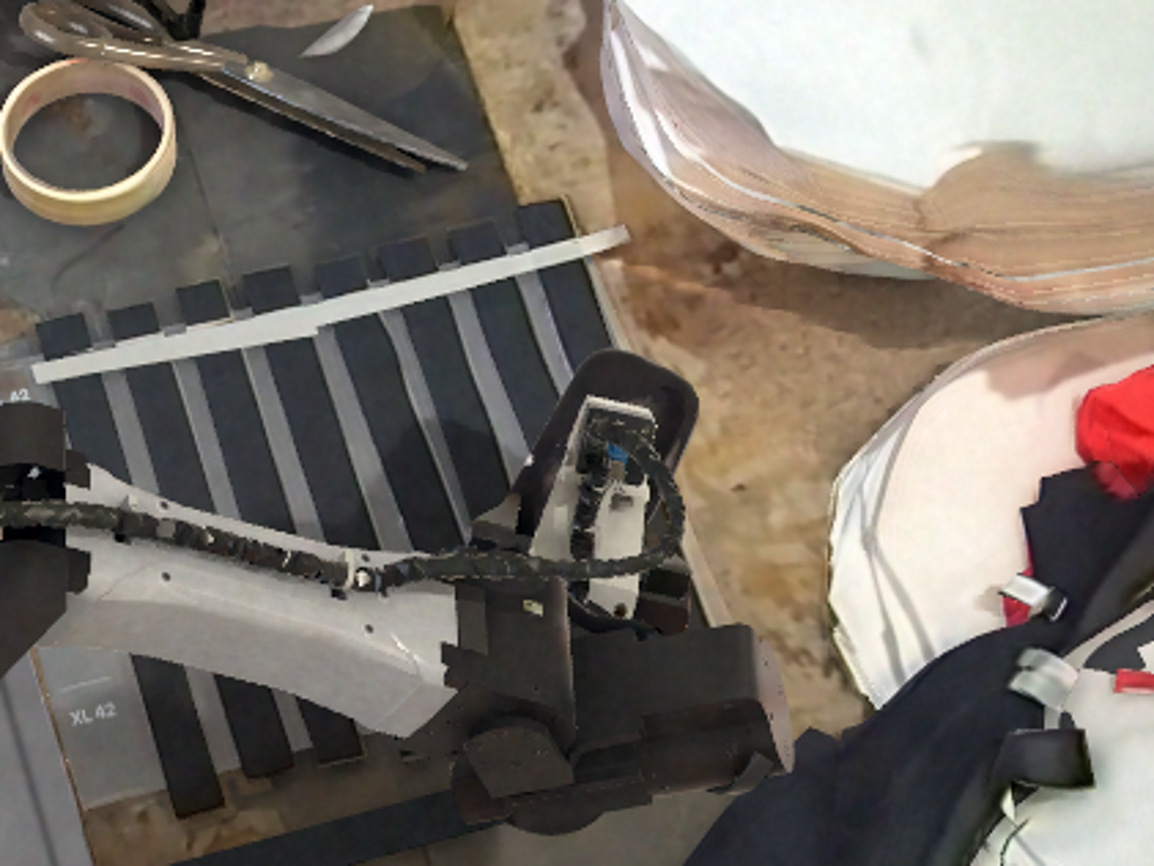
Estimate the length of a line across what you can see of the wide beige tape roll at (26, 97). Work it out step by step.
Actual size ≈ 9.0 cm
Opposite edges: (0, 141), (175, 141)
Size in pixels = 175 - 0 = 175 px
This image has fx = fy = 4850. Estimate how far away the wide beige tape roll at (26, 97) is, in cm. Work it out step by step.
Depth = focal length · actual size / size in pixels = 4850 · 9.0 / 175 = 249.4 cm
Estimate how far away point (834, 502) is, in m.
2.379
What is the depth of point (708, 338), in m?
2.436
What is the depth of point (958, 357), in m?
2.424
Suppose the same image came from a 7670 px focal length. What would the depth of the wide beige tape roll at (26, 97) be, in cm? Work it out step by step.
Depth = focal length · actual size / size in pixels = 7670 · 9.0 / 175 = 394.5 cm
